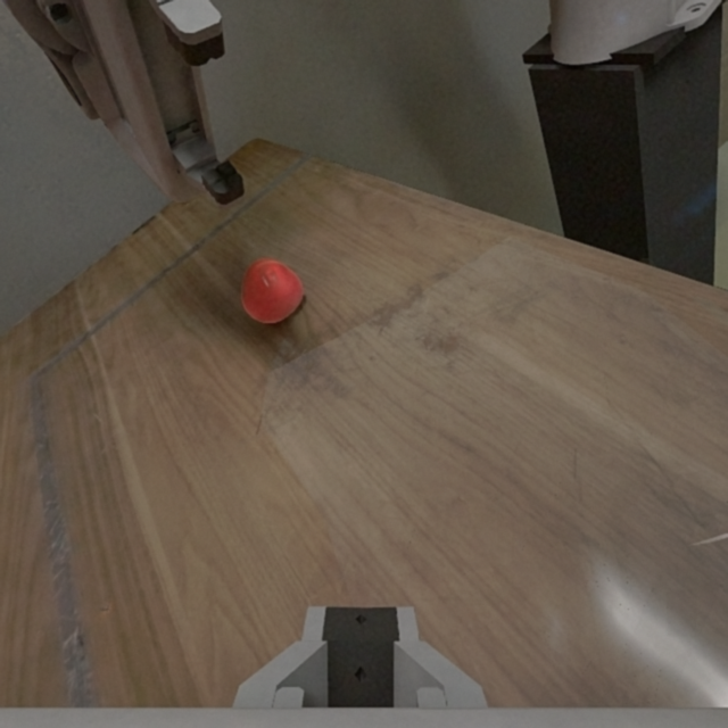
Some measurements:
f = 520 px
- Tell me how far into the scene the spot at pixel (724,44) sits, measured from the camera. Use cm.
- 143.3 cm
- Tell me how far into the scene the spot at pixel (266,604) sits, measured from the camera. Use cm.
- 32.0 cm
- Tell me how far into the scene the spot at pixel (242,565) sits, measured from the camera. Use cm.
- 34.6 cm
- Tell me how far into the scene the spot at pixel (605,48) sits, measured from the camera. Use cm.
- 53.5 cm
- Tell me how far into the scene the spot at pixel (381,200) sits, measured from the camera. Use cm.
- 57.2 cm
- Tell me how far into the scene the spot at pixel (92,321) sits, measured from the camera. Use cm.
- 71.4 cm
